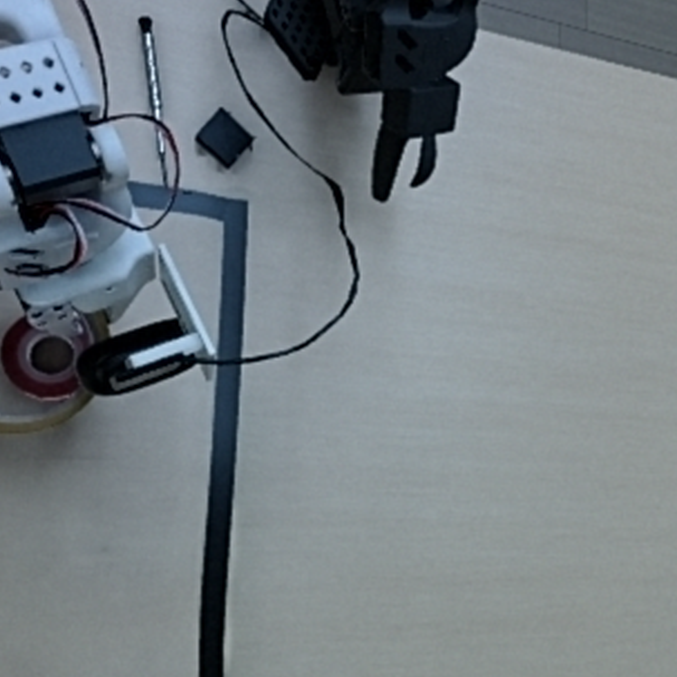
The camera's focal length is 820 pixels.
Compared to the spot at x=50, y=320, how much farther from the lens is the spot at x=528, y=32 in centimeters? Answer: 114.5 cm.
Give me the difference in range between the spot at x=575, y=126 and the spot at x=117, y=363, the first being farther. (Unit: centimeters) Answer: 25.4 cm.
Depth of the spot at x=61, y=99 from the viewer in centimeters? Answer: 34.4 cm.
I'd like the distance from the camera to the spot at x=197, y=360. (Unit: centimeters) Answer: 40.5 cm.
